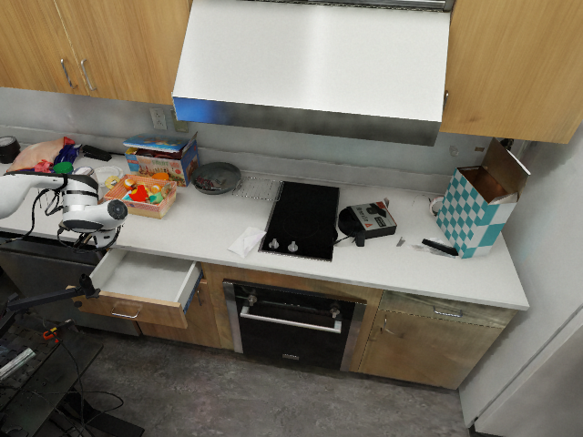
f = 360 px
Of the dark grey round pan at 232,174 and the checkered basket at 169,198, nearest the camera position is the checkered basket.
The segment joining the cupboard door at 417,353 and the oven door at 261,338 has a length of 0.74 m.
The image puts the checkered box at 471,197 at a depth of 1.34 m.
Compared with the white paper at 252,236, the oven door at 261,338 is farther from the lens by 0.26 m.
From where the picture was taken, the surface at 5,413 is about 1.09 m away.
Weighing the surface at 392,21 against the surface at 103,436 for camera distance, the nearer is the surface at 392,21.
